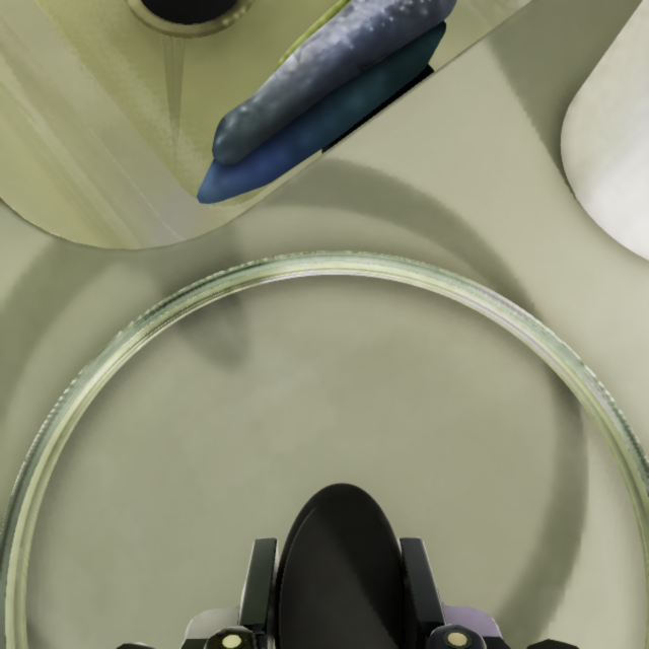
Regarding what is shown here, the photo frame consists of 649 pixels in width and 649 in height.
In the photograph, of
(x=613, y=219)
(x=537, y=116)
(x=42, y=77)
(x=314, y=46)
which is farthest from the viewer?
(x=42, y=77)

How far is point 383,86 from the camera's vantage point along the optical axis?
0.990 ft

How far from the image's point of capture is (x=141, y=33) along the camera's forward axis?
1.578ft

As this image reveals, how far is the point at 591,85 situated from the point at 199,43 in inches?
13.60

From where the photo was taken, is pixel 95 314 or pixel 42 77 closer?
pixel 95 314

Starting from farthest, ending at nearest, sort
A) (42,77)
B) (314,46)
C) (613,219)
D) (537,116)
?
(42,77) → (314,46) → (537,116) → (613,219)

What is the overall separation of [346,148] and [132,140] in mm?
265

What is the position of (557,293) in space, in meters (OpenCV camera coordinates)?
(0.094, -0.013, 0.247)

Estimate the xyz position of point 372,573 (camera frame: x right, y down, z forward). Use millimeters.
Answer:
(12, 65, 157)

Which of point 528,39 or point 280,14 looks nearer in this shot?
point 528,39

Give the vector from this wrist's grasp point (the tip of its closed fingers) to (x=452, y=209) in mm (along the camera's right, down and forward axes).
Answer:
(49, -118, 78)

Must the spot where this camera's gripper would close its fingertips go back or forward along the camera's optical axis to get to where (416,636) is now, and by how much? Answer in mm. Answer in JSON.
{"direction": "back", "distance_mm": 39}

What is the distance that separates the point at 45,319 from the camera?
0.245 metres

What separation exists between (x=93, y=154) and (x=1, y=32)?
13.2 cm

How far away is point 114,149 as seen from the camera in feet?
1.515

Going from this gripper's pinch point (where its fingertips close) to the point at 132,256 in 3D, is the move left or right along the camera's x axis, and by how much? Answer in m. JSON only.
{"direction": "left", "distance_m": 0.083}

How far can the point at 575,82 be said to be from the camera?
265mm

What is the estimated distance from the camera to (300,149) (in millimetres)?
296

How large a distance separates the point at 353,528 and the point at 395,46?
0.783 ft

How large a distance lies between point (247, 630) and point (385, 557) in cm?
4.3

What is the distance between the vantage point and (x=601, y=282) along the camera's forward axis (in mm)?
248

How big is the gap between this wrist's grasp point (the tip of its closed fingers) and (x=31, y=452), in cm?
11.3

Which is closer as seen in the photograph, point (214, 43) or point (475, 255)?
point (475, 255)

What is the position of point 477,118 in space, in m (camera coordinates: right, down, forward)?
(0.066, -0.089, 0.262)

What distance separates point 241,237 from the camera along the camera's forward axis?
25.1 cm

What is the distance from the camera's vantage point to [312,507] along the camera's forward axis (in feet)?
0.531

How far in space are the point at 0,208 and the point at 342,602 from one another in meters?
0.209
